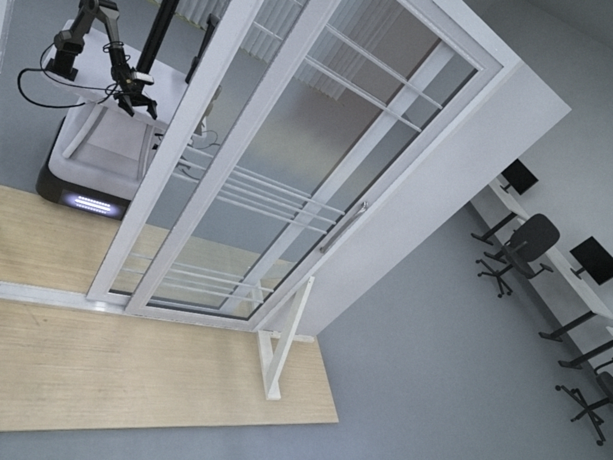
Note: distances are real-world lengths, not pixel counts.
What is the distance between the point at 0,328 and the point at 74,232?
64.0 centimetres

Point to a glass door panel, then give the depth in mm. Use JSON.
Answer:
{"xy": [233, 245], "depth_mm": 1811}

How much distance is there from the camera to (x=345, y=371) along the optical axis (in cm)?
265.7

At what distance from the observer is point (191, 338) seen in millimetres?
2120

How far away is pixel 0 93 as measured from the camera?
252.3cm

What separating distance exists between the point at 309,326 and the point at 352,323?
0.642 m

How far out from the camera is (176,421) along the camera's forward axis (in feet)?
5.865

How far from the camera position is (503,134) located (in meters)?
1.663

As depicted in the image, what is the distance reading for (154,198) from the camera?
1563 mm

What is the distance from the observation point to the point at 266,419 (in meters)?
2.055

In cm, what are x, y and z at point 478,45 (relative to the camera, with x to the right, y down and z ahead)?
(58.5, -62.8, 134.1)

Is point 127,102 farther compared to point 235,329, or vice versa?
point 235,329

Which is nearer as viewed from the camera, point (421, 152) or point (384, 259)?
point (421, 152)

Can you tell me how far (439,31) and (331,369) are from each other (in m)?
2.062

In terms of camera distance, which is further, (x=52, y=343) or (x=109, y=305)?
(x=109, y=305)

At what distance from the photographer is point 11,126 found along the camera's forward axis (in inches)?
94.33

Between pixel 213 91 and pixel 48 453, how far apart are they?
57.45 inches

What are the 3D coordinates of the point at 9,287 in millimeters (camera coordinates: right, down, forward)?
(-1322, 257, 1748)
